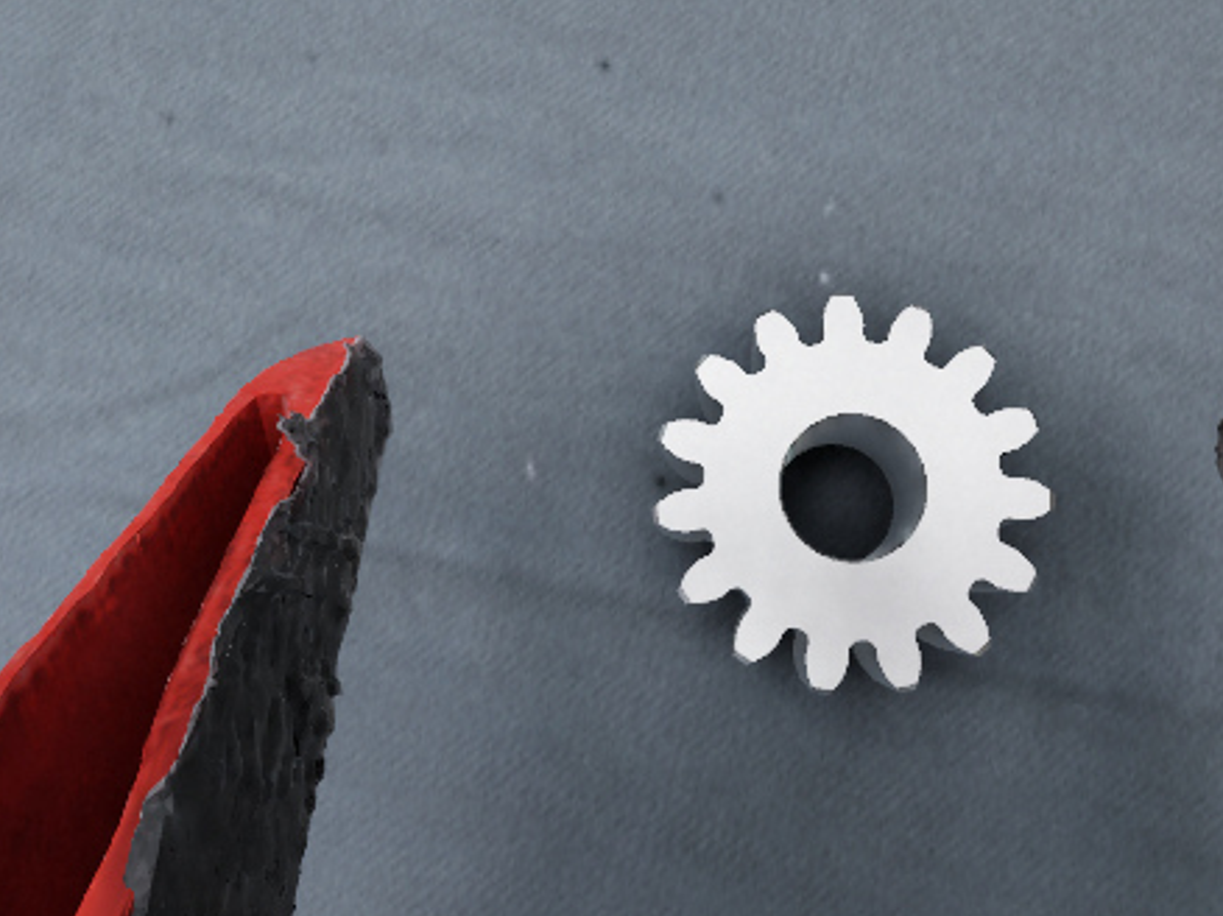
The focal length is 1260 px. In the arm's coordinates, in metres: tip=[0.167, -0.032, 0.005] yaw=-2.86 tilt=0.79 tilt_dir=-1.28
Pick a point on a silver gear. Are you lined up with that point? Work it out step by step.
Silver gear: pixel (922, 445)
Where the gripper would land if lowered straight down: (785, 485)
Error right in the picture ≈ 0.013 m
Error up in the picture ≈ 0.002 m
Picture right, in the arm's axes = (cos(yaw), sin(yaw)) = (cos(-2.86), sin(-2.86)) = (-0.961, -0.278)
Picture up, in the arm's axes = (-sin(yaw), cos(yaw)) = (0.278, -0.961)
Move = error right × picture right + error up × picture up = 0.013 × (-0.961, -0.278) + 0.002 × (0.278, -0.961) = (-0.012, -0.006) m
Goal = tip + move = (0.167, -0.032) + (-0.012, -0.006) = (0.155, -0.038) m
Length of the move = √((-0.012)² + (-0.006)²) = 0.013 m
Lined up (within 0.02 m)? 0.013 < 0.02, so yes
